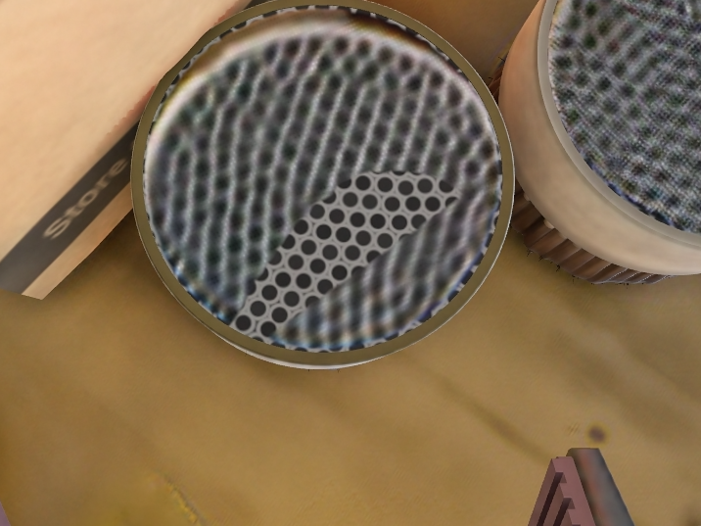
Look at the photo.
How much distance separates the camera from point (335, 308)? Answer in centimetres. Number only. 15.7
From the camera's point of view, is point (330, 260) or point (52, 46) farther away? point (330, 260)
Camera-to-point (414, 260) range? Answer in centimetres. Number only. 16.0
how far away is point (235, 140) from point (414, 260)
Answer in centimetres. Number only. 4.5
For the log: distance between point (52, 46) and point (335, 308)? Answer in centimetres. Number only. 7.3
What is the distance between the camera and point (332, 68)? Answer in centimetres. Number only. 16.6
From the camera, how far is point (235, 140)? Answer in centimetres. Number only. 16.1
Tell me if point (33, 182) is nearer to the camera than 30 cm. Write 1 for yes and 0 for no. 1
